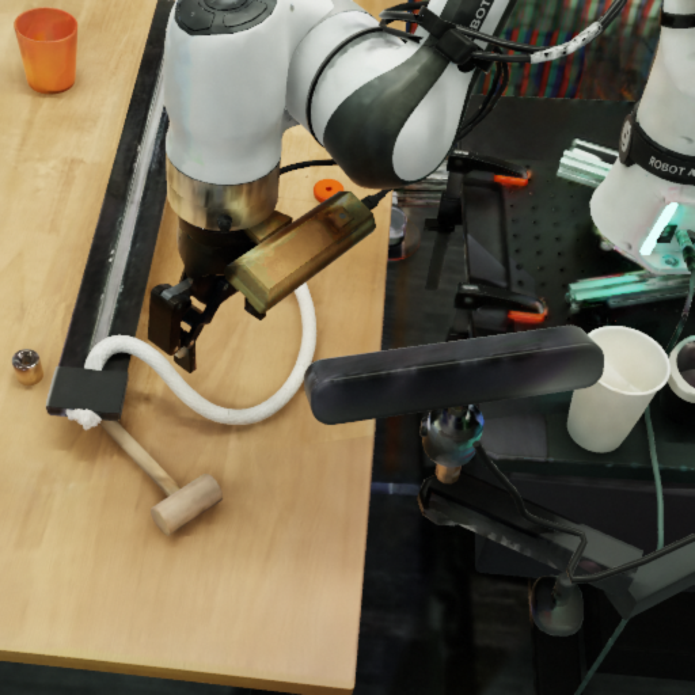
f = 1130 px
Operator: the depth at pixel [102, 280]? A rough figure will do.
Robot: 1.17 m
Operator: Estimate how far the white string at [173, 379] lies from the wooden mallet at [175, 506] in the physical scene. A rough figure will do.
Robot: 0.13 m
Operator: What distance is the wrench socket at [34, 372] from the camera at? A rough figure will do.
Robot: 1.14 m
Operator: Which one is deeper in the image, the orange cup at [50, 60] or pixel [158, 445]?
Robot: the orange cup at [50, 60]
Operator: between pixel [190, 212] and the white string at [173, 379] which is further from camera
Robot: the white string at [173, 379]
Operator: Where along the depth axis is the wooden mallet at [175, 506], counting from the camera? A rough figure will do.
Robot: 1.04 m
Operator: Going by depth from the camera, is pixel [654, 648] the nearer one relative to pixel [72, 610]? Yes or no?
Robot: no
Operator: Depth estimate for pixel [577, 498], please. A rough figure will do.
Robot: 1.20 m
